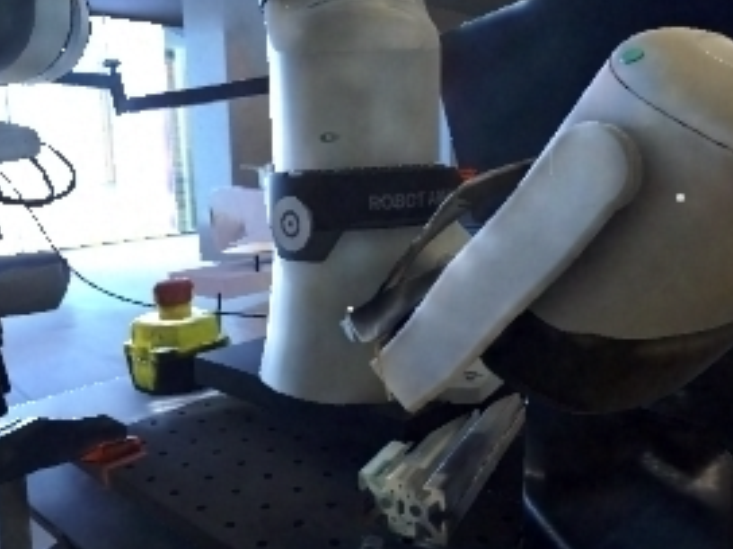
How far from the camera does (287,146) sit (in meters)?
0.392

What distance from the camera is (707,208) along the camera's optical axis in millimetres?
195

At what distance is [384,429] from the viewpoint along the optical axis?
36.8cm

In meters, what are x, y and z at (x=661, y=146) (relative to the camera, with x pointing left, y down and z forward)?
(-0.080, -0.036, 0.198)

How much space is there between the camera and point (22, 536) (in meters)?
0.359

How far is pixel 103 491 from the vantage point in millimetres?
384

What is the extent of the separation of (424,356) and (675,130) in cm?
10.5

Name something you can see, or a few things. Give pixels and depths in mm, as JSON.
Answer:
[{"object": "emergency stop button", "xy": [149, 367], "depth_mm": 542}]

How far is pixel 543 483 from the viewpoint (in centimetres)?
30.0

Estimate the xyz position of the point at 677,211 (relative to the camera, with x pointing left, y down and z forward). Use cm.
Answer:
(-8.4, -1.7, 19.8)

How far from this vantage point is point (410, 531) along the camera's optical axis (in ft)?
1.047

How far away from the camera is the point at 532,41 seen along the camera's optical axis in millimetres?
766
